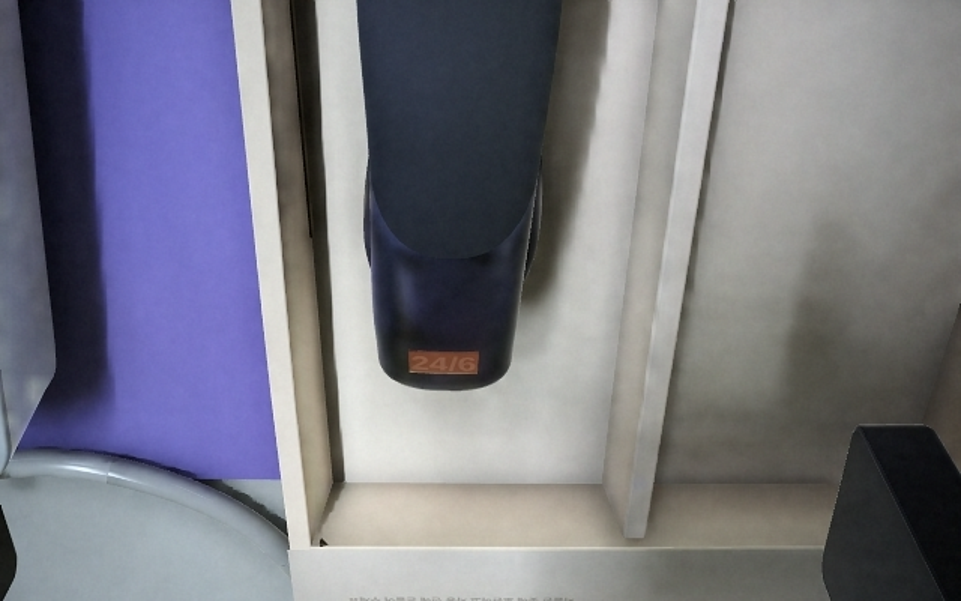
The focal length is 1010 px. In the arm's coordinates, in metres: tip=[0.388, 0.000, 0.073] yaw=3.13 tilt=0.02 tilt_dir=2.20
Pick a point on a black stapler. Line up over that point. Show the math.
Black stapler: at (436, 266)
Where the gripper would land: (440, 150)
Gap right in the image ≈ -0.001 m
Gap up in the image ≈ -0.025 m
Image right, in the arm's axes = (cos(yaw), sin(yaw)) = (cos(3.13), sin(3.13)) = (-1.000, 0.012)
Image up, in the arm's axes = (-sin(yaw), cos(yaw)) = (-0.012, -1.000)
Move = gap right × image right + gap up × image up = -0.001 × (-1.000, 0.012) + (-0.025) × (-0.012, -1.000) = (0.001, 0.025) m
Target = tip + move = (0.388, 0.000) + (0.001, 0.025) = (0.389, 0.025) m
Length of the move = √(0.001² + 0.025²) = 0.025 m
Lined up already (within 0.02 m)? 0.025 ≥ 0.02, so no
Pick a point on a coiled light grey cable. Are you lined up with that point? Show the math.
Coiled light grey cable: at (132, 480)
Where the gripper would land: (440, 150)
Gap right in the image ≈ -0.091 m
Gap up in the image ≈ -0.127 m
Image right, in the arm's axes = (cos(yaw), sin(yaw)) = (cos(3.13), sin(3.13)) = (-1.000, 0.012)
Image up, in the arm's axes = (-sin(yaw), cos(yaw)) = (-0.012, -1.000)
Move = gap right × image right + gap up × image up = -0.091 × (-1.000, 0.012) + (-0.127) × (-0.012, -1.000) = (0.093, 0.126) m
Target = tip + move = (0.388, 0.000) + (0.093, 0.126) = (0.481, 0.126) m
Length of the move = √(0.093² + 0.126²) = 0.157 m
Lined up (within 0.02 m)? 0.157 ≥ 0.02, so no
